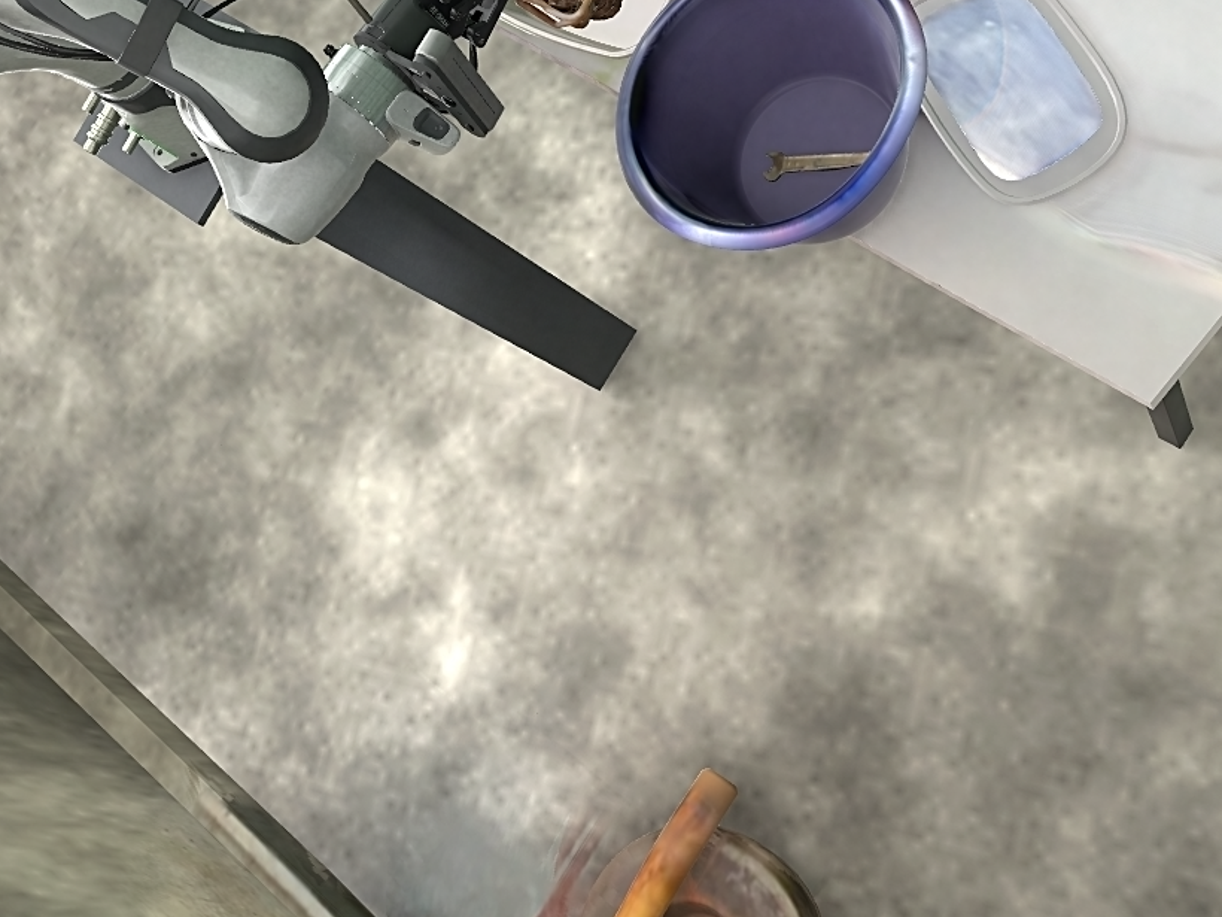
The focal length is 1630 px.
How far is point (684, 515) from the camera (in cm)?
287.4
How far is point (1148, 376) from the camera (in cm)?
143.1
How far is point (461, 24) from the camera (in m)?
1.477
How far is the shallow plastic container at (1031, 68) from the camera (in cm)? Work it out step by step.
Actual size ≈ 15.8 cm
Opposite edges: (937, 131), (1084, 33)
Size in pixels = √((1084 − 937)² + (131 − 33)²) = 177 px
Depth = focal length × actual size / size in pixels = 1630 × 15.8 / 177 = 145.5 cm
